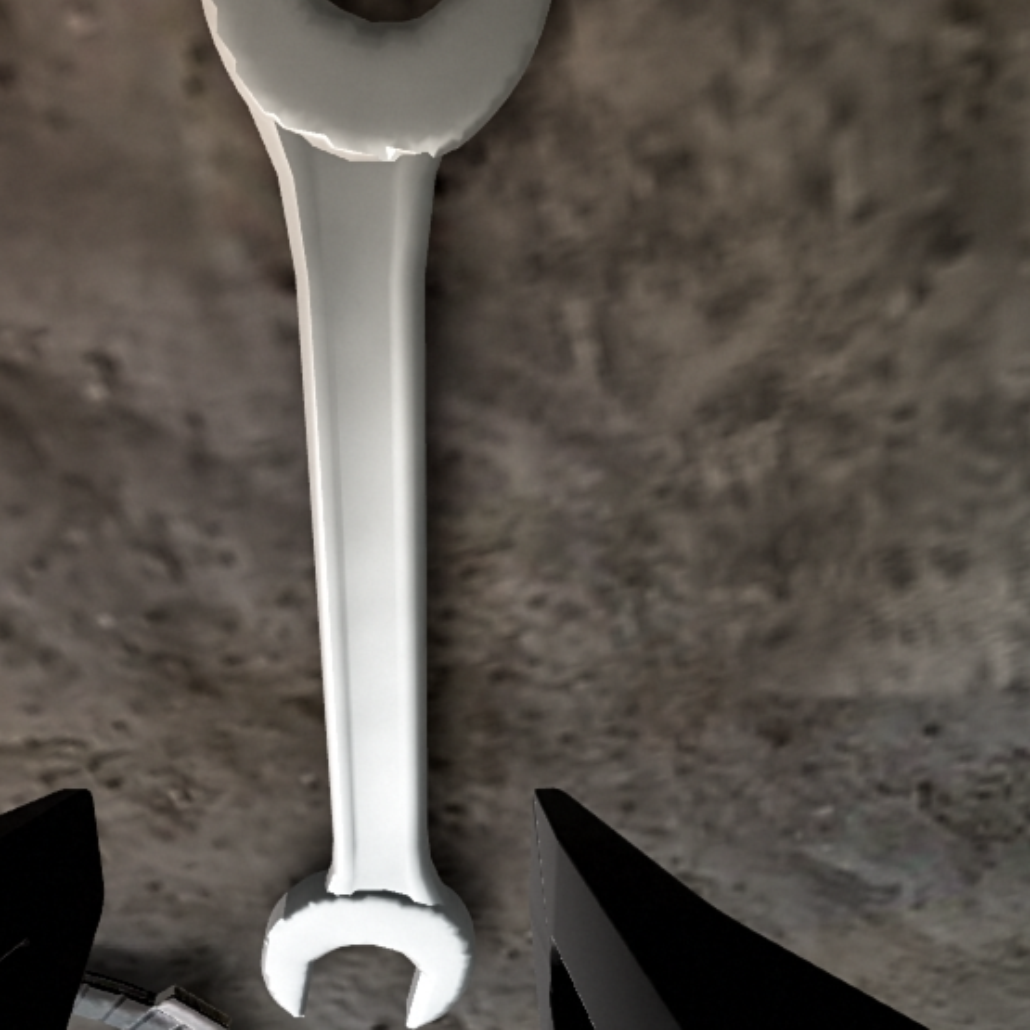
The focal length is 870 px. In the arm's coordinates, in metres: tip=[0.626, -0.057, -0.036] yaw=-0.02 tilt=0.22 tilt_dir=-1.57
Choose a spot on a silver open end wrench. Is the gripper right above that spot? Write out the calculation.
Silver open end wrench: at (362, 205)
Where the gripper would land: (350, 588)
Offset right in the image ≈ 0.004 m
Offset up in the image ≈ 0.055 m
Image right, in the arm's axes = (cos(yaw), sin(yaw)) = (cos(-0.02), sin(-0.02)) = (1.000, -0.020)
Image up, in the arm's axes = (-sin(yaw), cos(yaw)) = (0.020, 1.000)
Move = offset right × image right + offset up × image up = 0.004 × (1.000, -0.020) + 0.055 × (0.020, 1.000) = (0.005, 0.055) m
New position = tip + move = (0.626, -0.057) + (0.005, 0.055) = (0.631, -0.002) m
Distance to move = √(0.005² + 0.055²) = 0.055 m
Lined up (within 0.02 m)? 0.055 ≥ 0.02, so no
